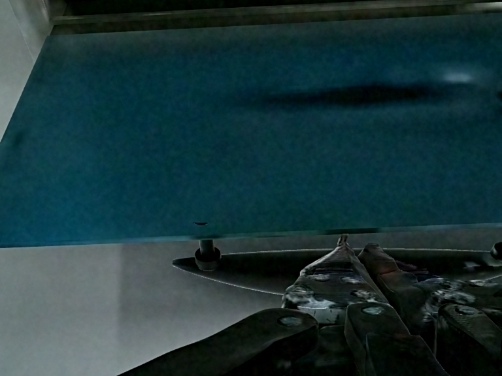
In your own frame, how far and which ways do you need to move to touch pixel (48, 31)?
154 millimeters left / 97 millimeters up / 118 millimeters forward
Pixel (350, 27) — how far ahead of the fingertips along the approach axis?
96 millimeters
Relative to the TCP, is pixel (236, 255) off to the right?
no
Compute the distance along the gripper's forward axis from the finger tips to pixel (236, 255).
23 millimeters
